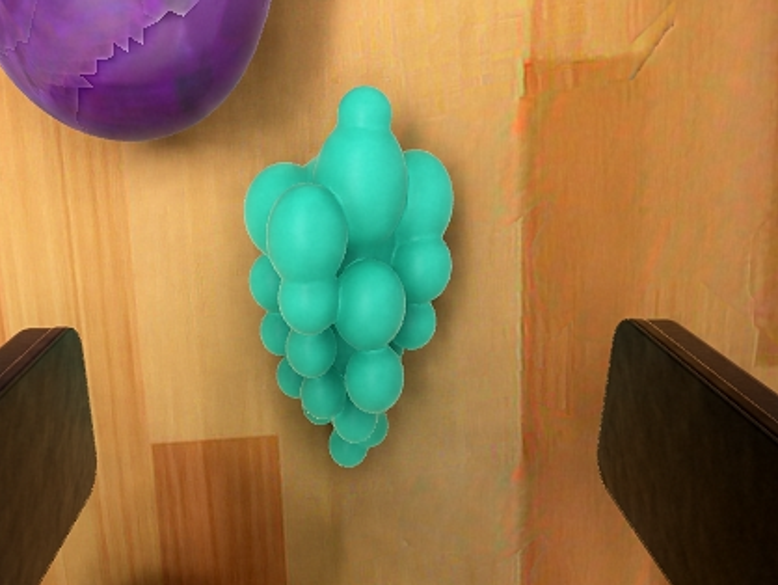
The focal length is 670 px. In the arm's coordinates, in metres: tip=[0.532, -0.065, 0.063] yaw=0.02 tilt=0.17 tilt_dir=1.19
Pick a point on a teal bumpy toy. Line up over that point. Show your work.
Teal bumpy toy: pixel (337, 248)
Going straight down, the gripper lands at: (321, 323)
Gap right in the image ≈ 0.002 m
Gap up in the image ≈ 0.014 m
Image right, in the arm's axes = (cos(yaw), sin(yaw)) = (cos(0.02), sin(0.02)) = (1.000, 0.020)
Image up, in the arm's axes = (-sin(yaw), cos(yaw)) = (-0.020, 1.000)
Move = gap right × image right + gap up × image up = 0.002 × (1.000, 0.020) + 0.014 × (-0.020, 1.000) = (0.002, 0.014) m
Goal = tip + move = (0.532, -0.065) + (0.002, 0.014) = (0.534, -0.051) m
Length of the move = √(0.002² + 0.014²) = 0.014 m
Lined up before moving (within 0.02 m)? 0.014 < 0.02, so yes
